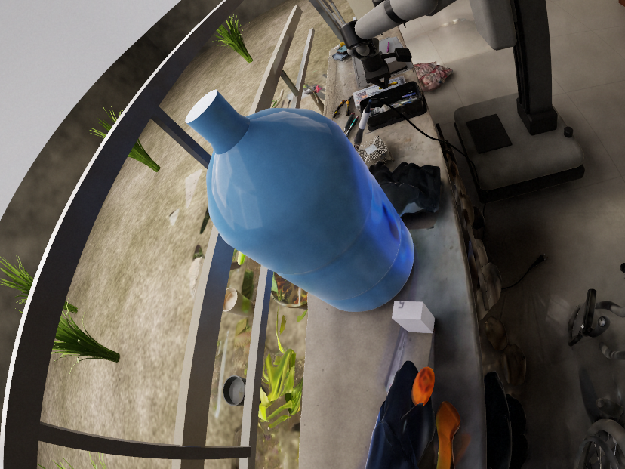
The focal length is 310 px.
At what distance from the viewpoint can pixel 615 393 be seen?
56.4 cm

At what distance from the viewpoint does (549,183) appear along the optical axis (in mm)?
960

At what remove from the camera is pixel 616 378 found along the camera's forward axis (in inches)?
23.05

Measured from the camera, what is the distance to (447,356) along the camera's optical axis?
502 millimetres

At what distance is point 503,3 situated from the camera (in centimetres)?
57.8

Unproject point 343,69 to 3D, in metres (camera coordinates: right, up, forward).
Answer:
(0.127, 0.702, 1.193)

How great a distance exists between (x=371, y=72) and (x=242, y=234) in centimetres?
63.4

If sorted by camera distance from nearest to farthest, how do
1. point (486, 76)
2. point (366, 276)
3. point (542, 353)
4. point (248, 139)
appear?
point (248, 139)
point (366, 276)
point (542, 353)
point (486, 76)

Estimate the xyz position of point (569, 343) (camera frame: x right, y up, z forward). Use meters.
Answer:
(0.711, -0.316, 0.625)

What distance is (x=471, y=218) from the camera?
2.546 feet

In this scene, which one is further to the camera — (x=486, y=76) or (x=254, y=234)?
(x=486, y=76)

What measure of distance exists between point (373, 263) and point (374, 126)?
0.554 m

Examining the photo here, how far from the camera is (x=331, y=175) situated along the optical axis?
376mm

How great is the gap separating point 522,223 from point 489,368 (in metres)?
0.571

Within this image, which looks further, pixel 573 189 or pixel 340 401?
pixel 573 189

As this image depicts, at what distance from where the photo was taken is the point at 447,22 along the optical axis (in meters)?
1.966

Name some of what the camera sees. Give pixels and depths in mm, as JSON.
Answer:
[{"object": "blue water jug", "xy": [303, 211], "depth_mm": 370}]

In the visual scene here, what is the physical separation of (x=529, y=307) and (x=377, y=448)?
32.30 inches
